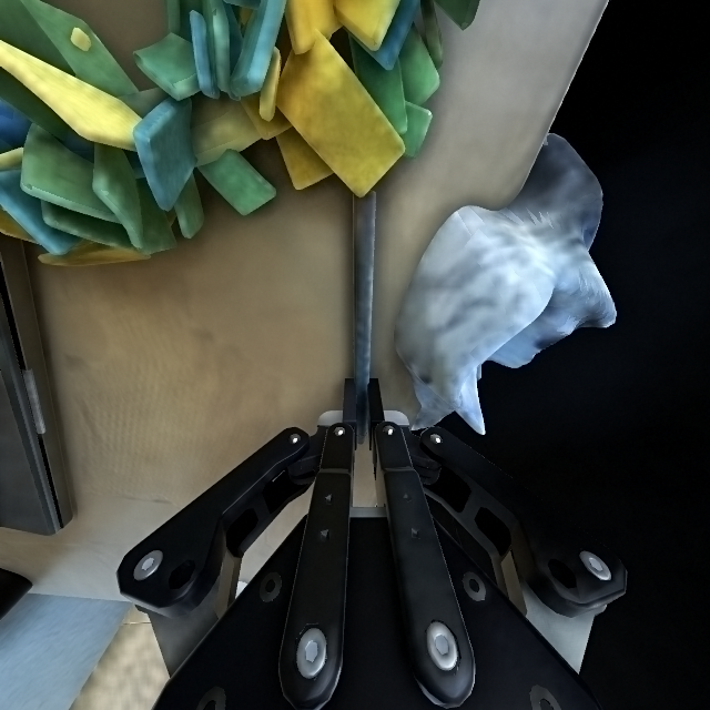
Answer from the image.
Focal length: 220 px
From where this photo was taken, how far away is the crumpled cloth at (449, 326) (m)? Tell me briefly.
About 0.087 meters from the camera.
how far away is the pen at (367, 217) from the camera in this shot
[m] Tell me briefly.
Looks like 0.088 meters.
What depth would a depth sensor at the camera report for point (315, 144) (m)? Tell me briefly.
0.068 meters from the camera.
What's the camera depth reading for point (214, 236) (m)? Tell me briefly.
Close to 0.100 meters.
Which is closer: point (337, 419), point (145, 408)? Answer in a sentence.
Point (337, 419) sits closer.
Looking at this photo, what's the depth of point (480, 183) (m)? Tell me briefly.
0.090 meters, roughly.
